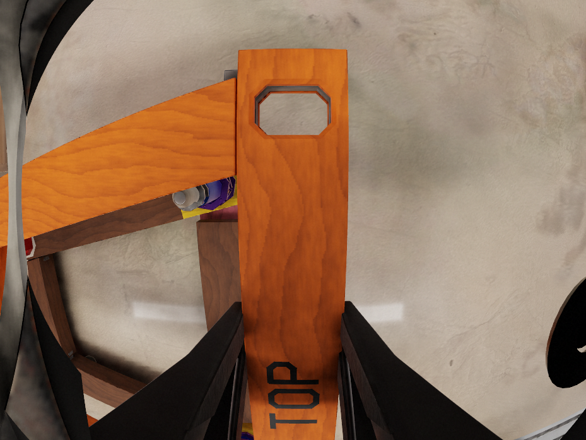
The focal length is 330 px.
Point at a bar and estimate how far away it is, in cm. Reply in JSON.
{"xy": [293, 243], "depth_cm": 8.9}
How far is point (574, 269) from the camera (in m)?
0.203
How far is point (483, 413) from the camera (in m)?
0.214
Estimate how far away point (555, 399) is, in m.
0.216
